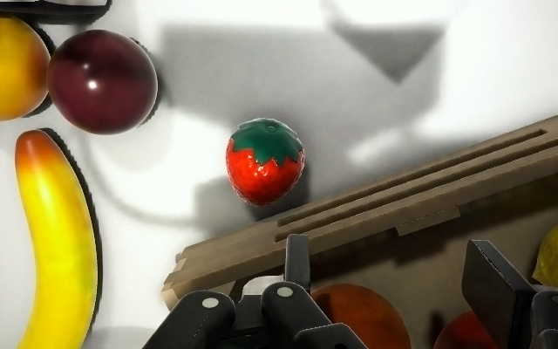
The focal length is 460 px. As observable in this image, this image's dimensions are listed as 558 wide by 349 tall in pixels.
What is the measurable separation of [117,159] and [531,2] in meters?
0.248

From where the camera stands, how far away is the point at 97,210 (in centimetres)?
29.3

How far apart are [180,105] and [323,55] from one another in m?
0.088

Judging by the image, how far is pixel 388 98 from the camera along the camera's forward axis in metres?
0.260

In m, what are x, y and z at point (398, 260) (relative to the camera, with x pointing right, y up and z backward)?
(0.073, -0.053, -0.282)

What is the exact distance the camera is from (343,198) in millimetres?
264

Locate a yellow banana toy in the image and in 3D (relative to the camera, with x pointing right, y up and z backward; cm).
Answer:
[71, 229], at (-11.9, -3.1, -26.6)

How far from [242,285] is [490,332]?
0.179 metres

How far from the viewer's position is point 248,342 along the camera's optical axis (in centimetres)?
11.3

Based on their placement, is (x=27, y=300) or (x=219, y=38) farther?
(x=27, y=300)

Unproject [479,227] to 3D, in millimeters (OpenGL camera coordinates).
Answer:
(119, -31, -272)

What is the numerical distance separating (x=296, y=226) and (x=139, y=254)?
0.113 m

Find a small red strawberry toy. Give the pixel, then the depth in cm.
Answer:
(260, 161), 23.0 cm

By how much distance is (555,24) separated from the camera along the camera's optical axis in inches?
9.56

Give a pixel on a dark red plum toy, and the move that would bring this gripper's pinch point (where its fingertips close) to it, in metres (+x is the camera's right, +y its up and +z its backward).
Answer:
(80, 74), offset (-0.132, 0.077, -0.050)

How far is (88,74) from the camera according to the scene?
218mm

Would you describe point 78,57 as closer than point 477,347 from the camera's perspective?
Yes

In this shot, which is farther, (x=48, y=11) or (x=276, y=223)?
(x=276, y=223)

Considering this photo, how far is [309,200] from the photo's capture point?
0.281 meters

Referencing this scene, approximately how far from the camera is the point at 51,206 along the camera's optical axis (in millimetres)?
259
